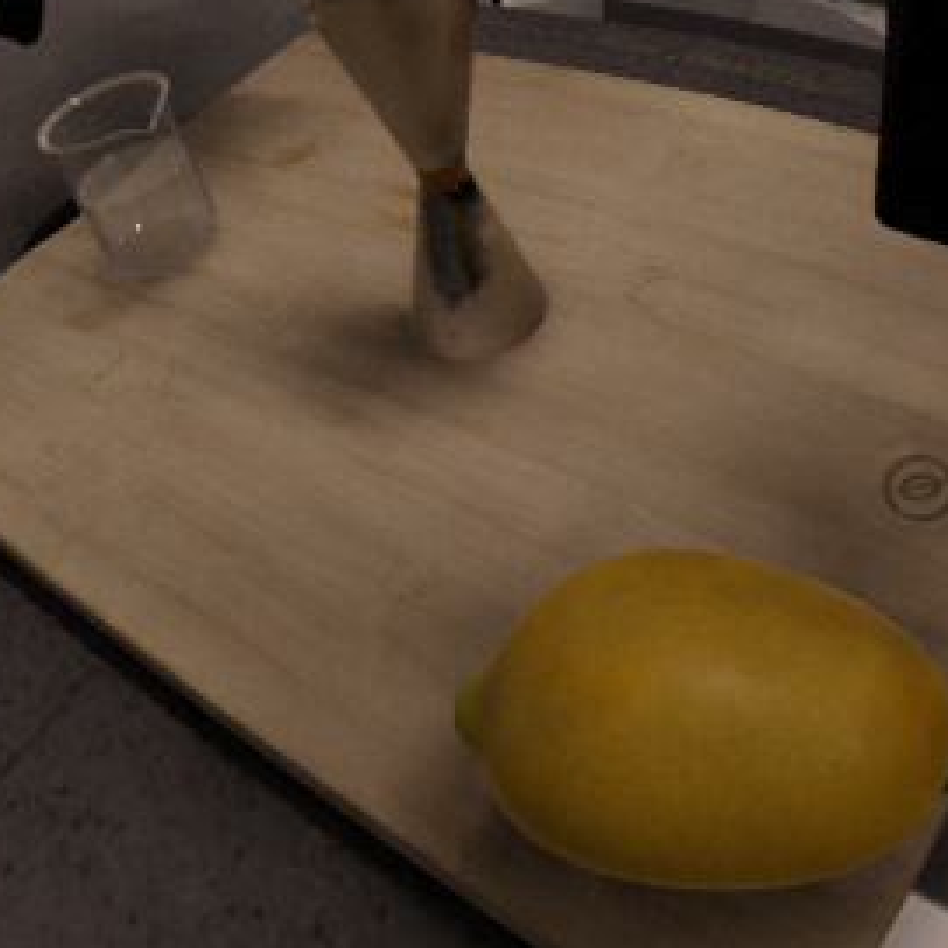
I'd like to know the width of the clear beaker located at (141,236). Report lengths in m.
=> 0.042 metres
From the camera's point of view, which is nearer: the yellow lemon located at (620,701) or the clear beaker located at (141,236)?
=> the yellow lemon
